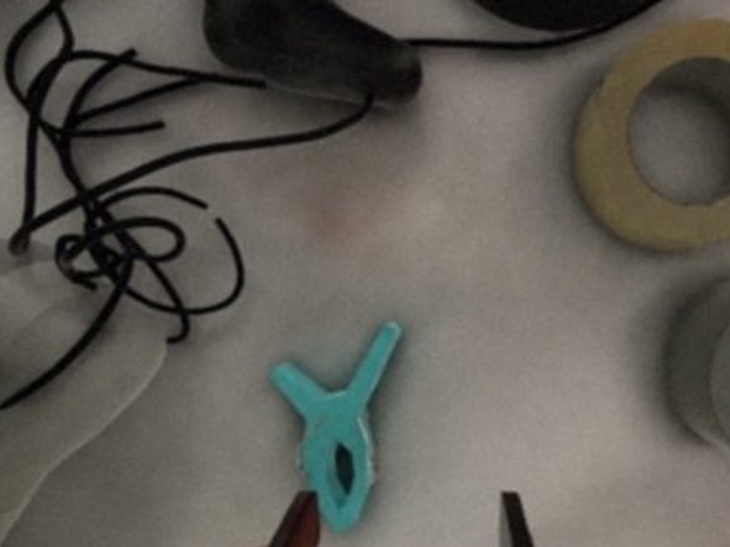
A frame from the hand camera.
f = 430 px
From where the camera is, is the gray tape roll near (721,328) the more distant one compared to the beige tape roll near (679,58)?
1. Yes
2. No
2

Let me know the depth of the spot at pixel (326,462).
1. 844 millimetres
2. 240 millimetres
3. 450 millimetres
2

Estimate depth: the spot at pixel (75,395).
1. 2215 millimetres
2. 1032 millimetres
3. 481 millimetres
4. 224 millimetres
4

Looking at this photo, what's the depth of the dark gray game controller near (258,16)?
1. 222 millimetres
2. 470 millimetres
1

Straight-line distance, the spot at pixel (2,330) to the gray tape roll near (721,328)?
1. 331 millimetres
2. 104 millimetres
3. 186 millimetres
1

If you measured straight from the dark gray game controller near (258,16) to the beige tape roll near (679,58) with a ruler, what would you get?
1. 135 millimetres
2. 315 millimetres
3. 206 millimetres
3

